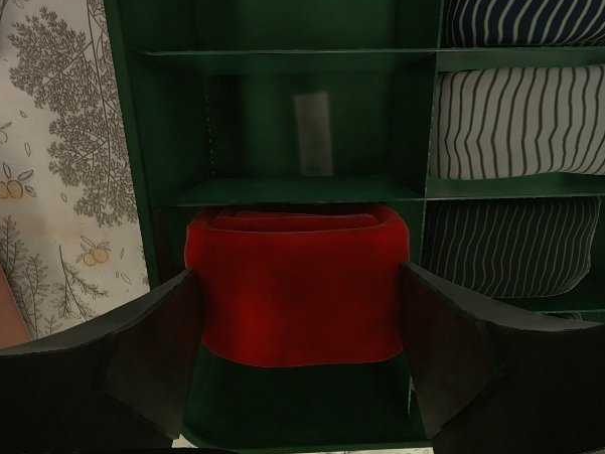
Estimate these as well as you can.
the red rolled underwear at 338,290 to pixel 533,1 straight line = 13 centimetres.
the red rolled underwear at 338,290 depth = 13 centimetres.
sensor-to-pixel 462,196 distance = 16 centimetres.
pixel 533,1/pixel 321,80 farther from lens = Pixel 321,80.
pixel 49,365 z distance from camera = 6 centimetres.
